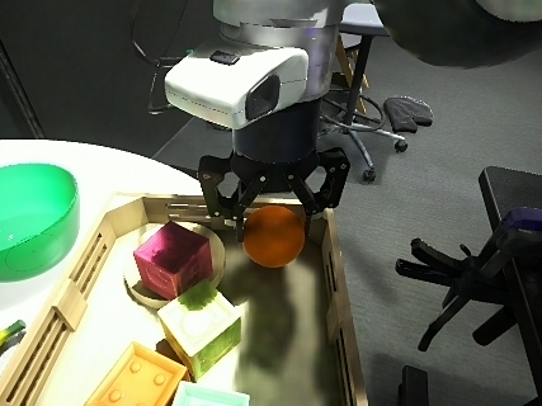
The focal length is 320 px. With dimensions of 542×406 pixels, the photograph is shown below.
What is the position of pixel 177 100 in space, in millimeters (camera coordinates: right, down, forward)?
(-59, -64, 203)

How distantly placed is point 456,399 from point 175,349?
1.024 m

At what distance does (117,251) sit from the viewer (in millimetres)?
393

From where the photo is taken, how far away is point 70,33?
1.093 meters

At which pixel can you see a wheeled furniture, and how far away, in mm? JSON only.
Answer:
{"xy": [370, 26], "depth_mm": 1372}

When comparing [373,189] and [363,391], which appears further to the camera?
[373,189]

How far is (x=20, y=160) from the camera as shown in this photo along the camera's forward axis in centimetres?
52.9

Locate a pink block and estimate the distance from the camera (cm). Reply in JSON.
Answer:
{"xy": [189, 255], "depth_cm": 30.7}

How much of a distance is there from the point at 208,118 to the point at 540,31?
0.153 m

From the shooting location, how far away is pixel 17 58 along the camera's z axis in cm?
93.5

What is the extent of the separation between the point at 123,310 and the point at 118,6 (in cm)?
138.2

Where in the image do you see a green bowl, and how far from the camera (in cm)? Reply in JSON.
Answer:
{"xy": [0, 217], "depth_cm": 39.4}

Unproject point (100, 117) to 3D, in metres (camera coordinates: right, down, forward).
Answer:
(-0.700, -0.352, 1.317)

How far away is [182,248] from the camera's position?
31.7 centimetres

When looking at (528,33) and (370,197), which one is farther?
(370,197)

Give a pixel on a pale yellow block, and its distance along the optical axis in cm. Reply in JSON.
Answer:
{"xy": [206, 340], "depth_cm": 26.5}

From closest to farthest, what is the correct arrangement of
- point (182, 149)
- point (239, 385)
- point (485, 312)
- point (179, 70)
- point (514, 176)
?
point (179, 70) < point (239, 385) < point (514, 176) < point (485, 312) < point (182, 149)

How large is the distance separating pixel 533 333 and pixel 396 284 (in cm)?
99.3

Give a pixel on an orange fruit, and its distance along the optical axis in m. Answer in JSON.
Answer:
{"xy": [282, 242], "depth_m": 0.332}

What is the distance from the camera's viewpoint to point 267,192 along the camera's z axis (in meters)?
0.313

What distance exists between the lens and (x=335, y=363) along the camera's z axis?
12.18 inches

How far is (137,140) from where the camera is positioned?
1596 millimetres
